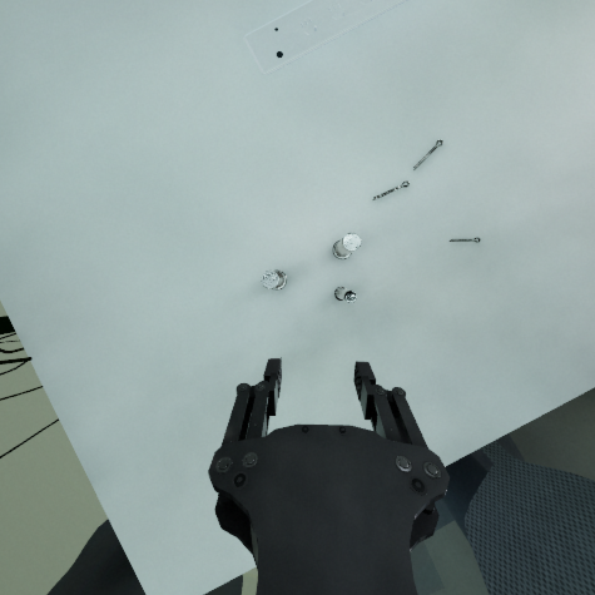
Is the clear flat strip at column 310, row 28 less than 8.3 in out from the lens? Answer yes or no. no
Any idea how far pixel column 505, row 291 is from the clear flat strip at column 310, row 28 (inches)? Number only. 16.9
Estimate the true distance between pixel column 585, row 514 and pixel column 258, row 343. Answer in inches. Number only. 16.0
